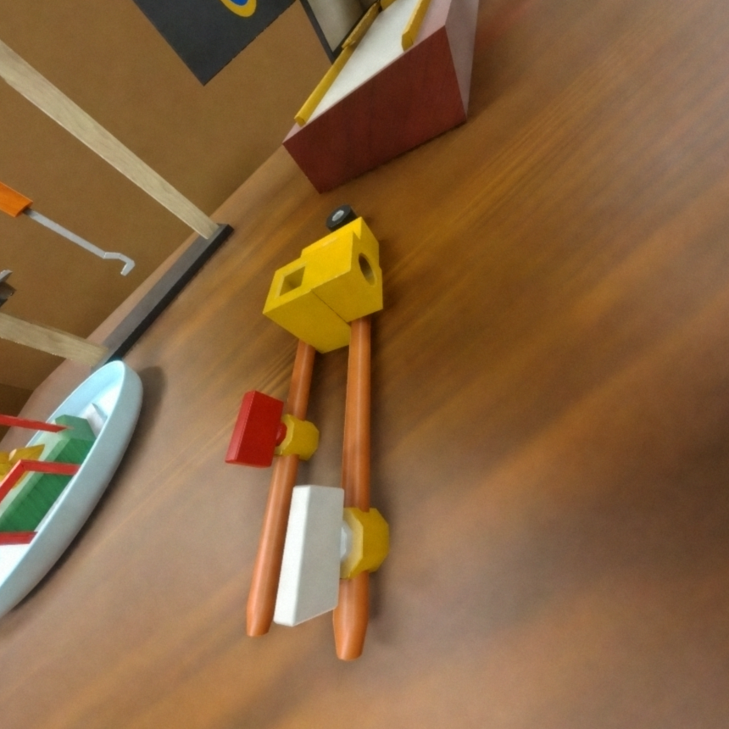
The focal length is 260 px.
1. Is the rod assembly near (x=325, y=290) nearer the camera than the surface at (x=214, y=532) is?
yes
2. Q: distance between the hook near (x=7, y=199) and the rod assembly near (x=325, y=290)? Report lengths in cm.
approx. 33.3 cm
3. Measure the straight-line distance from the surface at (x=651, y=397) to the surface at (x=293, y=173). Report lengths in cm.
approx. 41.6 cm
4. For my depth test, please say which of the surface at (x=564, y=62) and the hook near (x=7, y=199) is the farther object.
the hook near (x=7, y=199)
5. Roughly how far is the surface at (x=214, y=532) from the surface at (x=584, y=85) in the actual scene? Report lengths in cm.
approx. 28.4 cm
